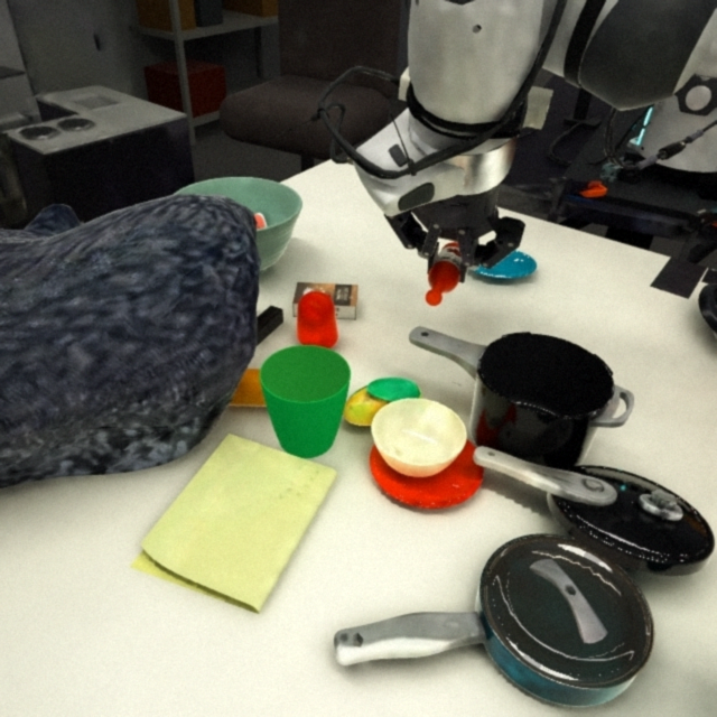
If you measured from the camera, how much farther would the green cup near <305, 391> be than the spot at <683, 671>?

approximately 16.2cm

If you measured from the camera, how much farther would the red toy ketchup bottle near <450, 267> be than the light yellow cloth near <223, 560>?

approximately 19.4cm

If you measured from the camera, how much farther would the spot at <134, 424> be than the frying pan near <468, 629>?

approximately 9.2cm

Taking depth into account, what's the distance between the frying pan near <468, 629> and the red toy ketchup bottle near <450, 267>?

approximately 36.8cm

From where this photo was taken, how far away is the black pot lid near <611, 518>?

approximately 45.8cm

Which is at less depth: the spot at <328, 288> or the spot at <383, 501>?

the spot at <383, 501>

